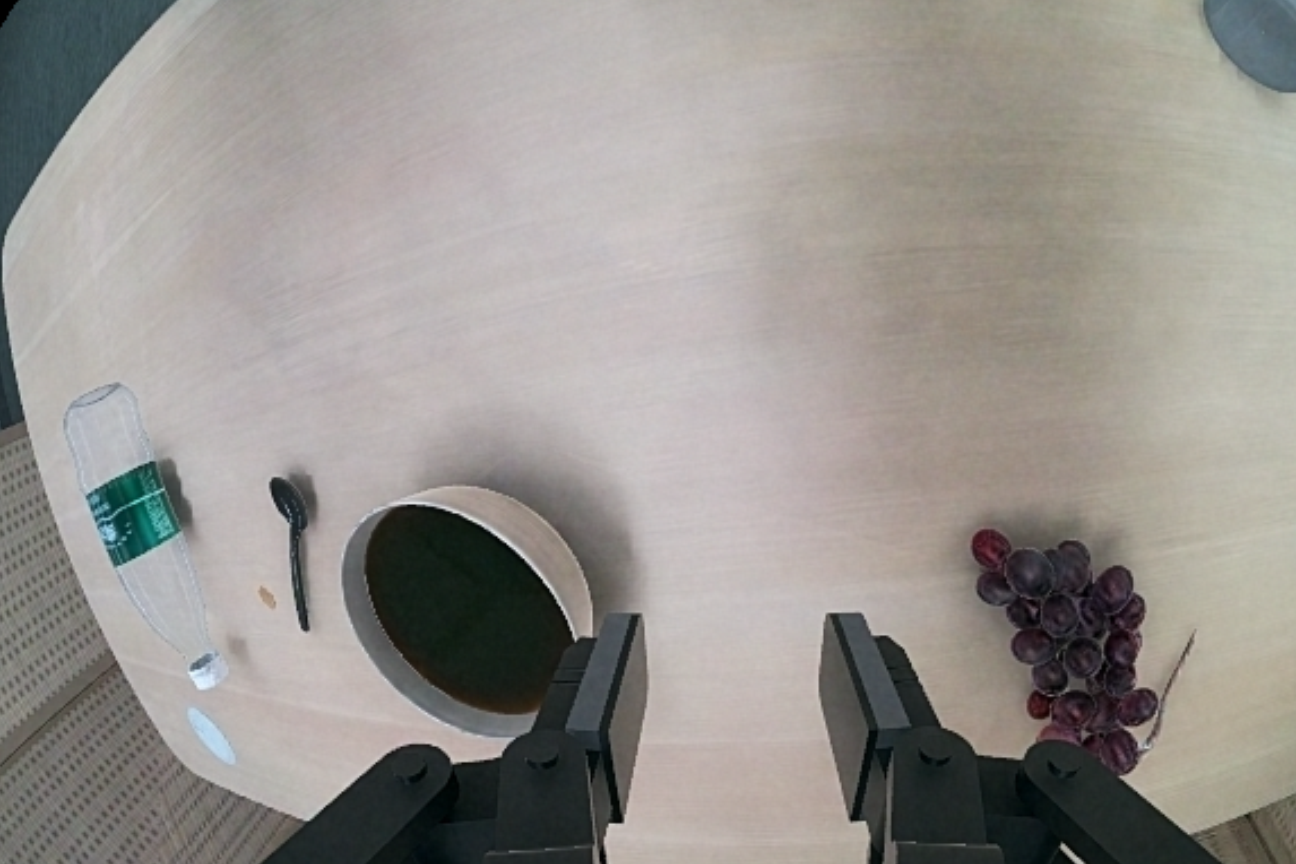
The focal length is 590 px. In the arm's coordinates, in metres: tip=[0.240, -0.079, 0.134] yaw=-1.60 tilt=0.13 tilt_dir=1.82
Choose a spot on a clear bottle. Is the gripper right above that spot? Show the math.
Clear bottle: at (127, 494)
Spot straight below the gripper: (770, 460)
Gap right in the picture ≈ -0.408 m
Gap up in the picture ≈ -0.021 m
Picture right, in the arm's axes = (cos(yaw), sin(yaw)) = (cos(-1.60), sin(-1.60)) = (-0.029, -1.000)
Picture up, in the arm's axes = (-sin(yaw), cos(yaw)) = (1.000, -0.029)
Move = gap right × picture right + gap up × picture up = -0.408 × (-0.029, -1.000) + (-0.021) × (1.000, -0.029) = (-0.009, 0.409) m
Goal = tip + move = (0.240, -0.079) + (-0.009, 0.409) = (0.231, 0.330) m
Length of the move = √((-0.009)² + 0.409²) = 0.409 m
Lined up (within 0.02 m)? 0.409 ≥ 0.02, so no
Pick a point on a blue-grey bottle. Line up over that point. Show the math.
Blue-grey bottle: at (1224, 46)
Spot straight below the gripper: (770, 460)
Gap right in the picture ≈ 0.194 m
Gap up in the picture ≈ 0.201 m
Picture right, in the arm's axes = (cos(yaw), sin(yaw)) = (cos(-1.60), sin(-1.60)) = (-0.029, -1.000)
Picture up, in the arm's axes = (-sin(yaw), cos(yaw)) = (1.000, -0.029)
Move = gap right × picture right + gap up × picture up = 0.194 × (-0.029, -1.000) + 0.201 × (1.000, -0.029) = (0.195, -0.200) m
Goal = tip + move = (0.240, -0.079) + (0.195, -0.200) = (0.435, -0.279) m
Length of the move = √(0.195² + (-0.200)²) = 0.279 m
Already lined up (within 0.02 m)? 0.279 ≥ 0.02, so no
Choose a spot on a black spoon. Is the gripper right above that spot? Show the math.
Black spoon: at (290, 510)
Spot straight below the gripper: (770, 460)
Gap right in the picture ≈ -0.269 m
Gap up in the picture ≈ -0.039 m
Picture right, in the arm's axes = (cos(yaw), sin(yaw)) = (cos(-1.60), sin(-1.60)) = (-0.029, -1.000)
Picture up, in the arm's axes = (-sin(yaw), cos(yaw)) = (1.000, -0.029)
Move = gap right × picture right + gap up × picture up = -0.269 × (-0.029, -1.000) + (-0.039) × (1.000, -0.029) = (-0.031, 0.270) m
Goal = tip + move = (0.240, -0.079) + (-0.031, 0.270) = (0.209, 0.191) m
Length of the move = √((-0.031)² + 0.270²) = 0.272 m
Lined up (within 0.02 m)? 0.272 ≥ 0.02, so no
